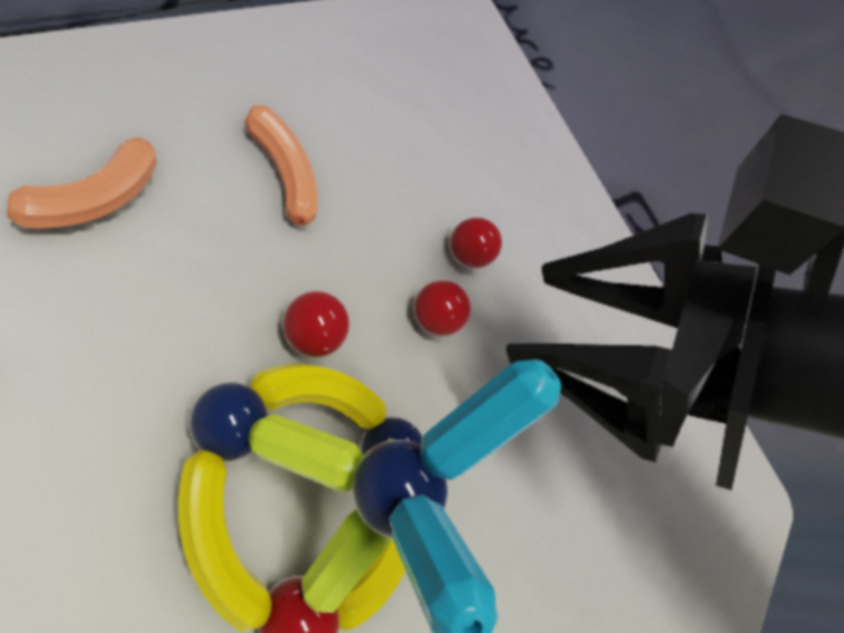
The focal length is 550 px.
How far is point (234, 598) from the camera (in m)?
0.22
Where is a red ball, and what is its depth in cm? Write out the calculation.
Pixel: (439, 318)
Edges: (413, 308), (470, 308)
Size in the image = 470 − 413 = 57 px
Physical size ≈ 3.4 cm
Depth = focal length × physical size / size in the image = 550 × 3.4 / 57 = 32.8 cm
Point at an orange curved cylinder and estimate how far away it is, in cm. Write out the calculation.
Pixel: (89, 191)
Edges: (14, 222), (157, 159)
Size in the image = √((157 − 14)² + (222 − 159)²) = 156 px
Physical size ≈ 7.1 cm
Depth = focal length × physical size / size in the image = 550 × 7.1 / 156 = 25.0 cm
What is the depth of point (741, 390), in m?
0.20
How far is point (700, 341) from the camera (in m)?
0.22
